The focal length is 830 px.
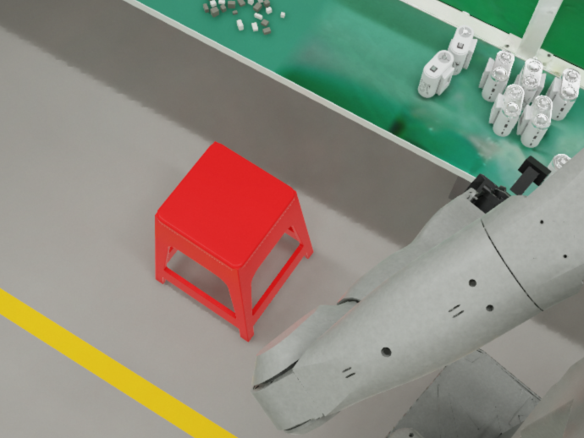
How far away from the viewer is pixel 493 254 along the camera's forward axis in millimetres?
805

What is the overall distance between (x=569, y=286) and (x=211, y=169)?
4.064 ft

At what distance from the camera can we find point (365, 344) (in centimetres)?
85.5

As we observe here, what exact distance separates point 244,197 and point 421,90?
0.49m

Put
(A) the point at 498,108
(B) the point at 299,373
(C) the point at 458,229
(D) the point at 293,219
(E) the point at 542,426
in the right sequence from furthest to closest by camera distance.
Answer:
(D) the point at 293,219
(A) the point at 498,108
(E) the point at 542,426
(C) the point at 458,229
(B) the point at 299,373

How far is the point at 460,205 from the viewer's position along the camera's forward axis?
3.851 ft

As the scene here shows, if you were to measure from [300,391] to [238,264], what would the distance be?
0.95 metres

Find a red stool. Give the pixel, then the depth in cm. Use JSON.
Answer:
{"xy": [221, 205], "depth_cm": 189.7}

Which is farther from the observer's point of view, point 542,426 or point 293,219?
point 293,219

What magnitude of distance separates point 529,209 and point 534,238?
0.03 m

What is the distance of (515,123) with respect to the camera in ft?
5.32

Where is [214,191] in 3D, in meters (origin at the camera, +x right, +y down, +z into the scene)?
(-0.180, -0.064, 1.911)

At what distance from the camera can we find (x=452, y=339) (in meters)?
0.83

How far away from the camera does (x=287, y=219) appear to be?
6.434 ft

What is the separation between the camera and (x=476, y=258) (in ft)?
2.67

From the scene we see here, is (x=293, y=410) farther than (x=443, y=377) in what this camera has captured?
No

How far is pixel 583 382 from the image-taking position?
113.1 cm

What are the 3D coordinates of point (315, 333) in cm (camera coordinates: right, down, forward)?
(2.7, 13.4, 96.0)
